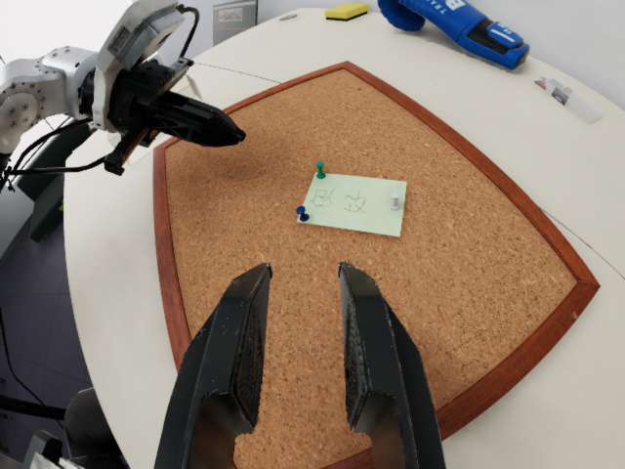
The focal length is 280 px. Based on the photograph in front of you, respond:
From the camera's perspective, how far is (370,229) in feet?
0.619

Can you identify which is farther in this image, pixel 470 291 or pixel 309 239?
pixel 309 239

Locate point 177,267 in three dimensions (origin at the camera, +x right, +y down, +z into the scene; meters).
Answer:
(-0.111, 0.027, 0.206)

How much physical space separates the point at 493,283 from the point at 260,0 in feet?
3.659

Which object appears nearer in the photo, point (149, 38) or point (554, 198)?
point (149, 38)

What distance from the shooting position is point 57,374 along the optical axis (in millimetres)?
963

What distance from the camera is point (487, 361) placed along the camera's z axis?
0.420ft

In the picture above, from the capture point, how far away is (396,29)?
43.1cm

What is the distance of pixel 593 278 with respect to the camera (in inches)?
4.99

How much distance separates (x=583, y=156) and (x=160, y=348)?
472 mm

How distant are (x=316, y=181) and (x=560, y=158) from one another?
0.878 ft

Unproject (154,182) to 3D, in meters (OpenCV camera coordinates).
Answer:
(-0.177, -0.059, 0.271)

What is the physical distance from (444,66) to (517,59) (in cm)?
12.3

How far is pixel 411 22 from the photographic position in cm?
39.3

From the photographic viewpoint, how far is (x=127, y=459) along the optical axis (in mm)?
134

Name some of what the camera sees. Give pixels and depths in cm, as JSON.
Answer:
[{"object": "blue boxing glove", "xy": [471, 32], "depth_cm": 30.3}, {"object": "clear plastic case", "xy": [562, 88], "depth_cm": 25.4}, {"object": "green note", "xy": [363, 211], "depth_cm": 19.8}, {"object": "yellow sponge", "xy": [354, 10], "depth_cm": 49.1}]

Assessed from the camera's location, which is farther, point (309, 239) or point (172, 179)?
point (172, 179)

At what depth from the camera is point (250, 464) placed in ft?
0.396
